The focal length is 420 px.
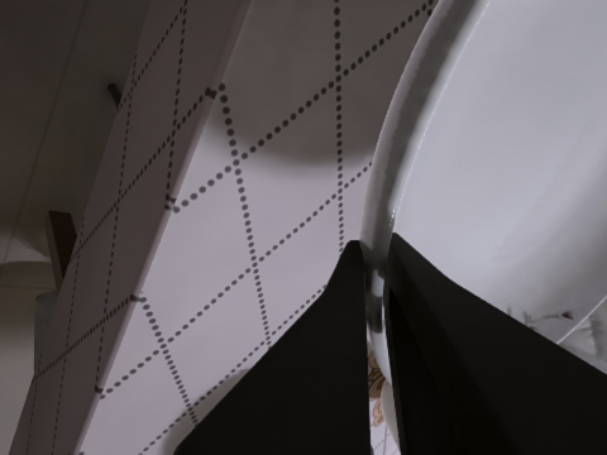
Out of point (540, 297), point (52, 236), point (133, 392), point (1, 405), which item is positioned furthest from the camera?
point (1, 405)

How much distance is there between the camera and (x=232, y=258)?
22.3cm

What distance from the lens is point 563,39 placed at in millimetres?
129

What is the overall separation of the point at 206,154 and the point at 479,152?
113 millimetres

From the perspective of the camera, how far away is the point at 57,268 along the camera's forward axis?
0.759 meters

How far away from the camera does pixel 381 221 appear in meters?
0.085

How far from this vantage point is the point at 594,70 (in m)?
0.146

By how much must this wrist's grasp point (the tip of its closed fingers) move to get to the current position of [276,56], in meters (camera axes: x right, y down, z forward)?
(-0.030, -0.081, 0.067)

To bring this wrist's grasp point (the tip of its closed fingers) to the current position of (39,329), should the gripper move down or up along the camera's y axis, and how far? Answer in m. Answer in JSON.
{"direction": "down", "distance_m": 0.181}

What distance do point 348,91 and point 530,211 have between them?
0.338 ft

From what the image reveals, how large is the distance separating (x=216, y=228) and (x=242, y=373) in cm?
11.7

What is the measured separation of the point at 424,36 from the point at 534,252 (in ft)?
0.506

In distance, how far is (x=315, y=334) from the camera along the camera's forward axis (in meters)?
0.061

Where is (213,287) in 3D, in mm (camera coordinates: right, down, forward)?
(-48, 32, 226)

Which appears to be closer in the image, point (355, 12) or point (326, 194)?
point (355, 12)

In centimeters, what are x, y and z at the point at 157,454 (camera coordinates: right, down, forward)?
(-9.2, 14.4, 27.2)

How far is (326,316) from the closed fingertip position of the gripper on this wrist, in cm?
4.8

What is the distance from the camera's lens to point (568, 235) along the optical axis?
0.668ft

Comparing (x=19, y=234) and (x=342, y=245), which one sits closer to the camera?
(x=342, y=245)

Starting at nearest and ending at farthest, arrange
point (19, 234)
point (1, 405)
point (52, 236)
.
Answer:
1. point (52, 236)
2. point (19, 234)
3. point (1, 405)

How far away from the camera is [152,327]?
0.218m

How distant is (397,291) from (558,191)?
0.446 ft

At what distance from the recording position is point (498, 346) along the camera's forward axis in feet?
0.169

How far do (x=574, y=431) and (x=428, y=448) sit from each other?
0.051m

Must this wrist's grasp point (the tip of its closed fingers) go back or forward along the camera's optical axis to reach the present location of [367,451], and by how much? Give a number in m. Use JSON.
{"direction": "back", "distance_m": 0.072}

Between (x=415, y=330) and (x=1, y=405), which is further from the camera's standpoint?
(x=1, y=405)

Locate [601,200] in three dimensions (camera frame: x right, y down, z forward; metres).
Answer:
(0.151, -0.014, 0.201)
